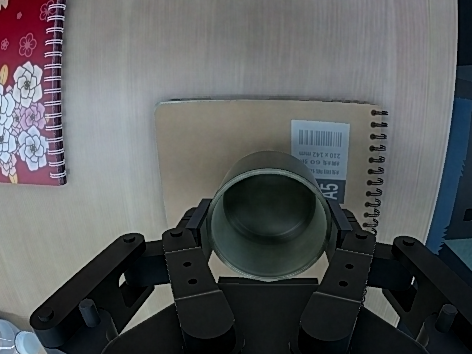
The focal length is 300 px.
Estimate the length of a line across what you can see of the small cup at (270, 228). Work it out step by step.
True size: about 6.1 cm
Opposite edges: (238, 162), (294, 275)
Size in pixels = sqrt((294 - 238)^2 + (275 - 162)^2) = 126 px
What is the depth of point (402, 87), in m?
0.184
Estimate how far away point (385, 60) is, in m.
0.178
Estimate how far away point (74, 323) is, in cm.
7.0
